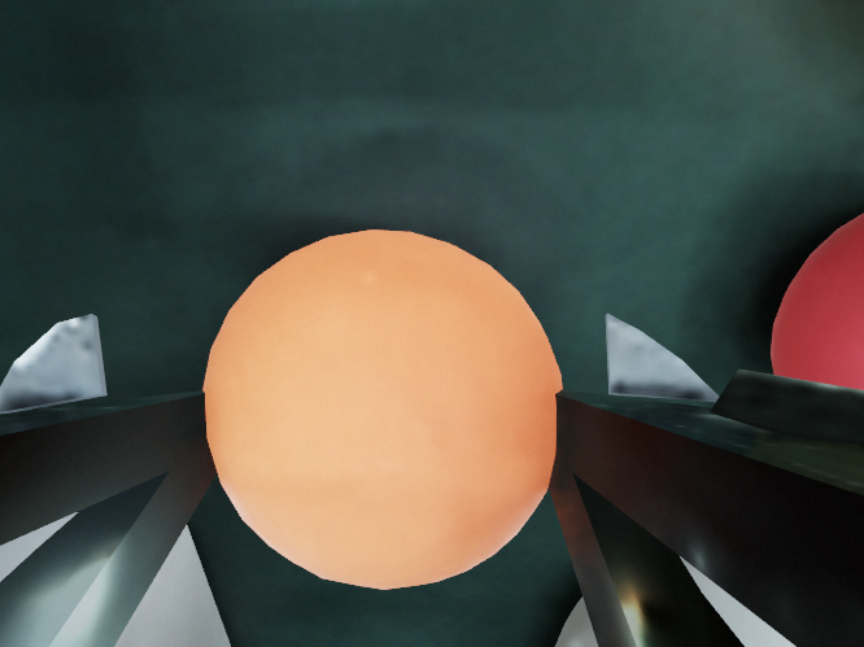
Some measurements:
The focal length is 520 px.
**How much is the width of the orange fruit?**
about 4.9cm

